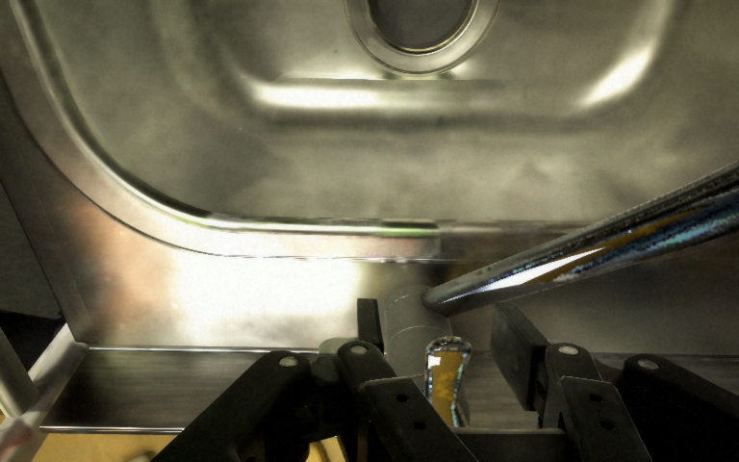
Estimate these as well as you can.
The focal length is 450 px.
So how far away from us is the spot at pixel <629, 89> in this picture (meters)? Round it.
approx. 0.37 meters
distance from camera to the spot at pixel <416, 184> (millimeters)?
approx. 320 millimeters
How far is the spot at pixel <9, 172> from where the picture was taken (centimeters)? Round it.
approx. 26 centimeters
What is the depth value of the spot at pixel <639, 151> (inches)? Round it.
approx. 13 inches
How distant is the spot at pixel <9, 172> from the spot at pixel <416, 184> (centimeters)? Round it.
approx. 25 centimeters
